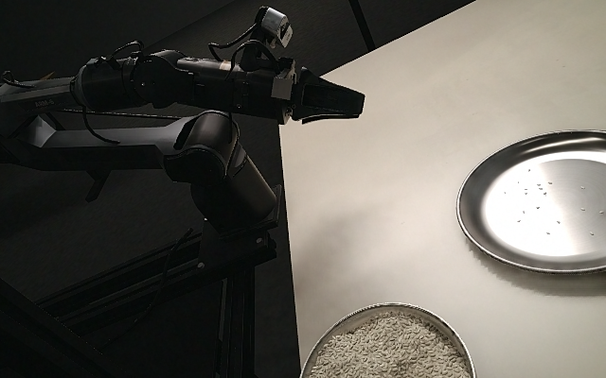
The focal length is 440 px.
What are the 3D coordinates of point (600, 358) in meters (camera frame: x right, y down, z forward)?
(0.224, 0.128, 0.335)

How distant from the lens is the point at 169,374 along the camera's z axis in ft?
1.81

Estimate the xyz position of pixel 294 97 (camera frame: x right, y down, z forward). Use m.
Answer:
(-0.009, -0.093, 0.453)

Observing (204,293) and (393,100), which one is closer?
(204,293)

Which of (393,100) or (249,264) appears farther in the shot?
(393,100)

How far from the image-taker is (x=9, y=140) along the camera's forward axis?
55.8 centimetres

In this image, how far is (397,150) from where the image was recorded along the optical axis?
0.64 m

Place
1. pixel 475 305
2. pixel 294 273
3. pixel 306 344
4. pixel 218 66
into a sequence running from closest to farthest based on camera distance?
pixel 475 305 < pixel 306 344 < pixel 218 66 < pixel 294 273

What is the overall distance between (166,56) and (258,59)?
0.10 meters

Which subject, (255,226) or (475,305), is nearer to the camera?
(475,305)

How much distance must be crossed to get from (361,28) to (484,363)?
117.1 cm

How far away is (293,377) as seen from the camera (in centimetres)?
132.4

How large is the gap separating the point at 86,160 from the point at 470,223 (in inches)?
18.97

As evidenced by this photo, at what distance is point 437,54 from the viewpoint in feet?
2.62

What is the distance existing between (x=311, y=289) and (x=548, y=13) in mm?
608

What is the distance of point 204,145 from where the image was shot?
1.758 feet

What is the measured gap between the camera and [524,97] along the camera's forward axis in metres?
0.60

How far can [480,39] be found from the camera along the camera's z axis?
77.1 cm

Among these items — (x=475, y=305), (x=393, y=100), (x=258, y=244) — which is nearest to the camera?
(x=475, y=305)

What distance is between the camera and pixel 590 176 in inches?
18.07

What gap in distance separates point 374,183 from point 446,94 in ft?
0.67

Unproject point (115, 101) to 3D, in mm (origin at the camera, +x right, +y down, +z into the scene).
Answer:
(-217, -102, 516)

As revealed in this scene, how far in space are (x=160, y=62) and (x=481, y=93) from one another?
45.0 centimetres
